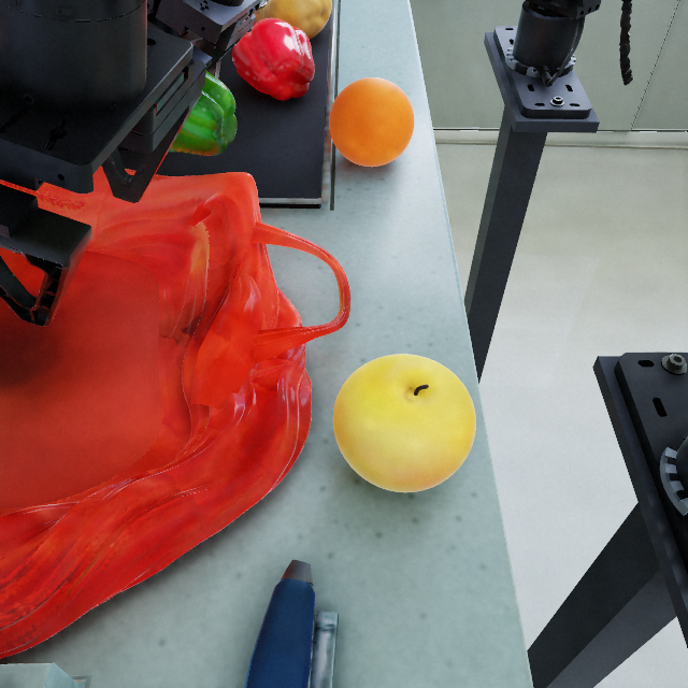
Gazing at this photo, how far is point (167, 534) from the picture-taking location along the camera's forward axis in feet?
1.085

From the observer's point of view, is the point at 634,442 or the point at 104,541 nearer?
the point at 104,541

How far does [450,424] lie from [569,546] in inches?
38.07

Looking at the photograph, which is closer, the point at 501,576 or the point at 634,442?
the point at 501,576

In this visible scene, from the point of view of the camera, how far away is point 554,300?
160.2 centimetres

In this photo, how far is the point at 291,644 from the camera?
0.975 feet

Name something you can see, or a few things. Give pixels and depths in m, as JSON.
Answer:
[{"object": "red toy pepper", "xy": [280, 71], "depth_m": 0.624}, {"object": "yellow toy apple", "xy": [398, 447], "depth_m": 0.328}, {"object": "toy orange", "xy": [378, 103], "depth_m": 0.547}]

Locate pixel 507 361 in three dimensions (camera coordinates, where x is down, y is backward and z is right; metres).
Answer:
(0.041, -1.465, 0.375)

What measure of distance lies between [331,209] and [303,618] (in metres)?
0.355

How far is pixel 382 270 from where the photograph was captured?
1.660 ft

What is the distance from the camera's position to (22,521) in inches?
11.94

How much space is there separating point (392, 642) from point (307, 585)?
0.172 feet

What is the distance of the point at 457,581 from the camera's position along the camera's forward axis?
1.123 feet

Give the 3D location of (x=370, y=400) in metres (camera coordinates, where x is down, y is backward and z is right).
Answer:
(0.030, -0.338, 0.014)

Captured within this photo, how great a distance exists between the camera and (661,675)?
1.029 m

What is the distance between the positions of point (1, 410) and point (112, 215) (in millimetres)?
180

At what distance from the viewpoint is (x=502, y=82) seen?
697mm

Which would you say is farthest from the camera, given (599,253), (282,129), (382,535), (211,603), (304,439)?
(599,253)
